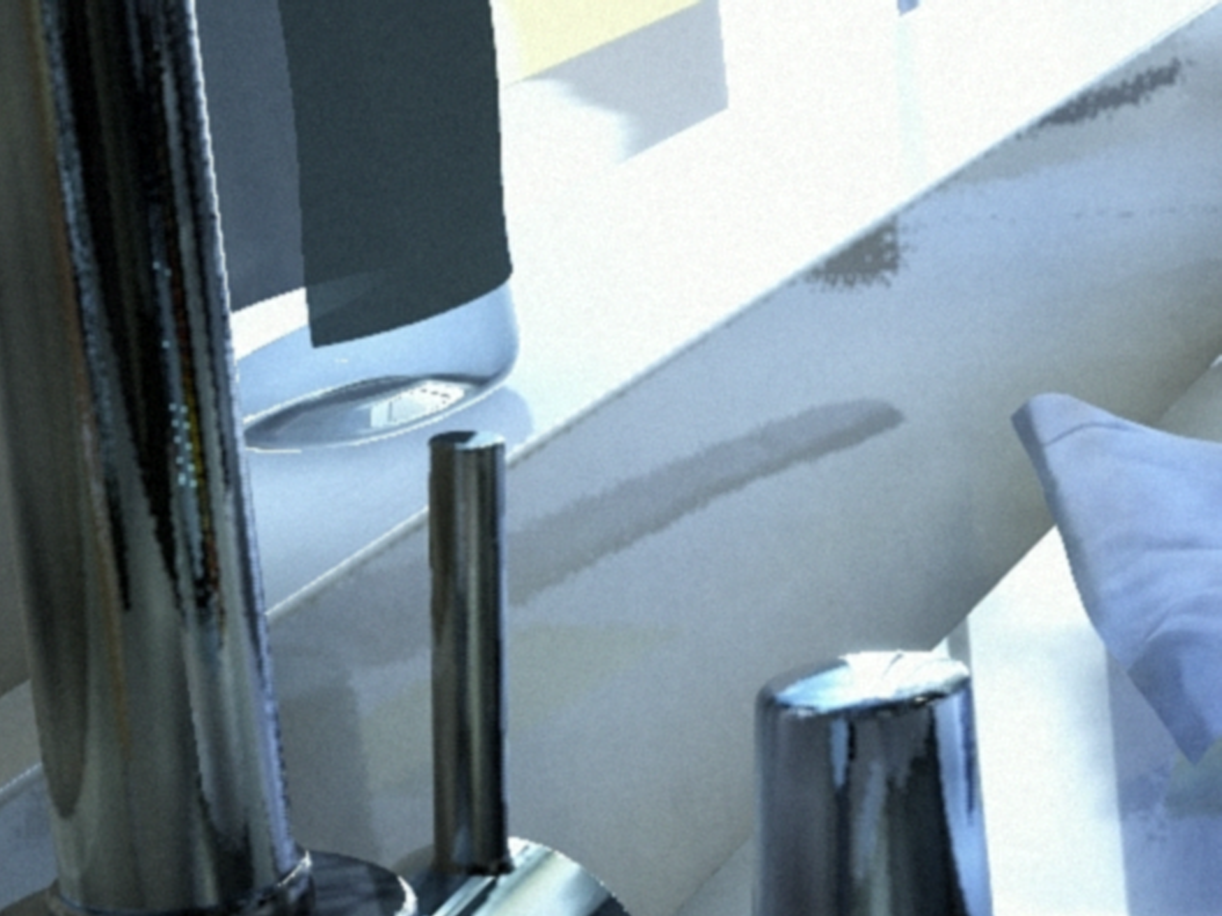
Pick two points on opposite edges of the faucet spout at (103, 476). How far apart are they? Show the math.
Physical span ≈ 2.7 cm
Opposite edges: (5, 489), (247, 459)
Span in pixels = √((247 − 5)² + (489 − 459)²) = 244 px
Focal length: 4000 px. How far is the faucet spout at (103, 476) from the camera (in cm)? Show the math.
Distance from the camera = focal length × physical span ÷ span in pixels = 4000 × 2.7 ÷ 244 = 44.3 cm
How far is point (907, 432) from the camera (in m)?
0.910
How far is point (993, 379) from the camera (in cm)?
97.5
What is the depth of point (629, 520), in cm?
75.1
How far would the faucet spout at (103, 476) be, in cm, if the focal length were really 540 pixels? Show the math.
Distance from the camera = focal length × physical span ÷ span in pixels = 540 × 2.7 ÷ 244 = 6.0 cm
